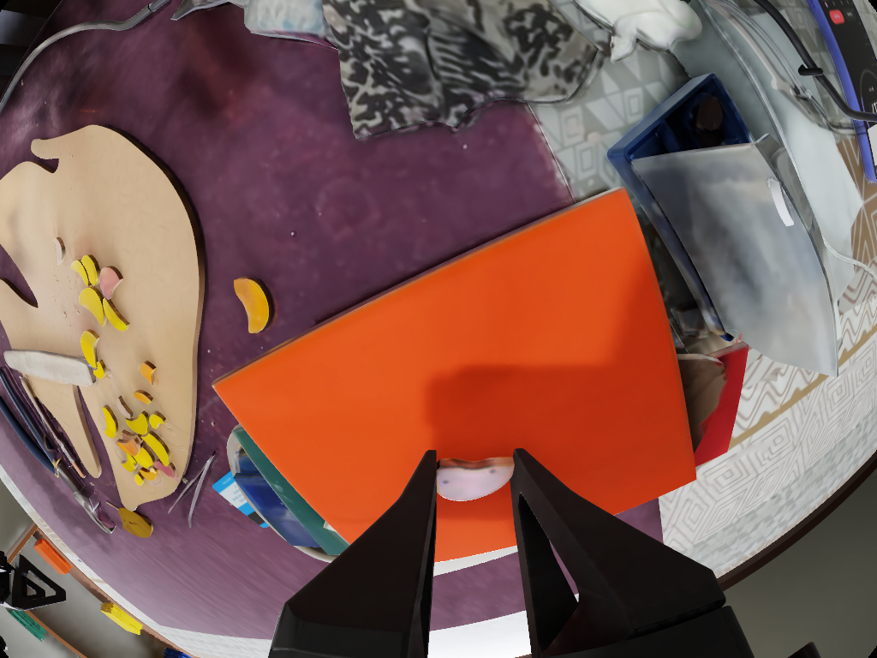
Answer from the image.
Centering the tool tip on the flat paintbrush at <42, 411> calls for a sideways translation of 396 millimetres left.
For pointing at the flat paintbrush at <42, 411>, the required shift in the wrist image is down.
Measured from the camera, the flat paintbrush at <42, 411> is 208 millimetres away.
